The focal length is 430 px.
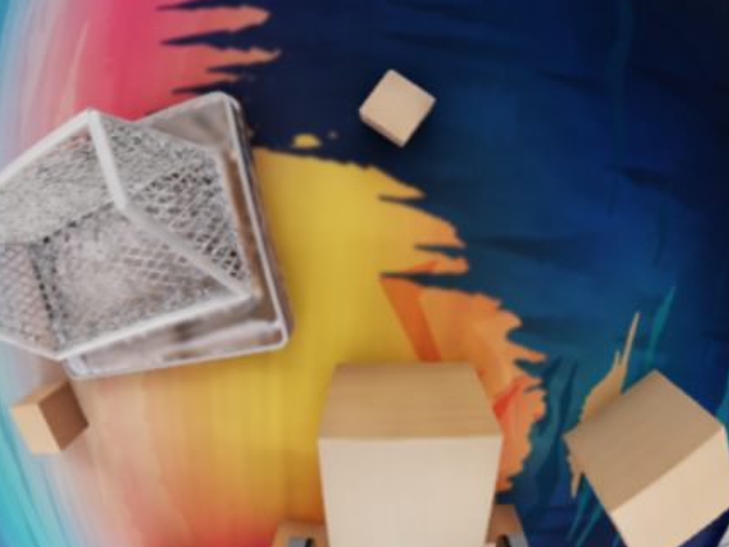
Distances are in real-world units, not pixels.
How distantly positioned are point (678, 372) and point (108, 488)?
33.8 cm

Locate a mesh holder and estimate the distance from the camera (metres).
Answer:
[149,222], 0.097 metres

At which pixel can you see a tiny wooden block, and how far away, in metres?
(394, 91), 0.140 metres

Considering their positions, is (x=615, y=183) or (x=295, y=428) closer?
(x=615, y=183)

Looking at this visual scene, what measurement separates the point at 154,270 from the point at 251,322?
0.152 feet

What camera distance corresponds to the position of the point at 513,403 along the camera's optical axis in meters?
0.181

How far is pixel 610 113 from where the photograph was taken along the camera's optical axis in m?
0.153

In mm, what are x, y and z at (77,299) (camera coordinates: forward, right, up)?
(166, -133, -9)

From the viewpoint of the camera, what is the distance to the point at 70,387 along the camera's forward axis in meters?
0.192

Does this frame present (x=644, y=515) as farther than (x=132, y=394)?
No

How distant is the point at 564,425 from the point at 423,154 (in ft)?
0.471

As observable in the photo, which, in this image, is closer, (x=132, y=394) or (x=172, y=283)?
(x=172, y=283)

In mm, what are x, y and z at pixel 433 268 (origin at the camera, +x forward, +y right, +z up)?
(171, 28, 2)

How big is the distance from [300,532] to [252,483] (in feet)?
0.122

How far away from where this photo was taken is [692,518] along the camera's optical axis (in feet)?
0.415

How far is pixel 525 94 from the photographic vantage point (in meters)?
0.155

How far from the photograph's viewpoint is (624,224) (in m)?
0.162

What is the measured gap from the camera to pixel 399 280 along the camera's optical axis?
17.3 cm

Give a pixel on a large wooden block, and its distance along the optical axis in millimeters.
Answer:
[440, 484], 127 millimeters

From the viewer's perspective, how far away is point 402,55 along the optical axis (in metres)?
0.154

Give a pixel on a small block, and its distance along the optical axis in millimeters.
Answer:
(60,408), 180 millimeters
